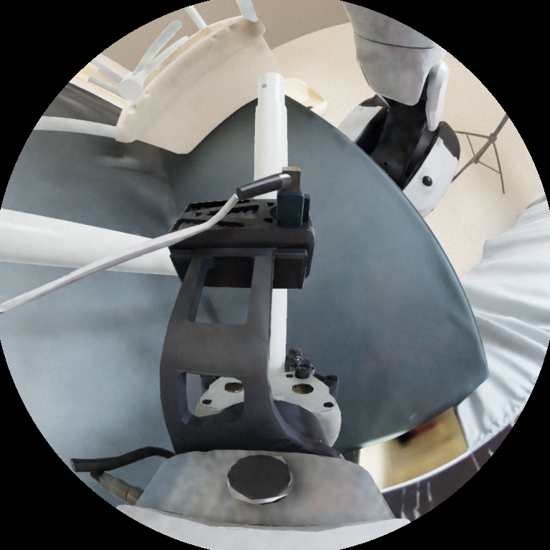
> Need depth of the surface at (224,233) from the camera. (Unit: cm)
7.6 cm
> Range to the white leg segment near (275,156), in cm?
12.6 cm
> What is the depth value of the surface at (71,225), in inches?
2.5 in
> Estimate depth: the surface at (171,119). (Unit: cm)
31.1 cm
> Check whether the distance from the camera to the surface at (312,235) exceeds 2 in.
Yes
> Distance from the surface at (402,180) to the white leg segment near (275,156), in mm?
1037 mm
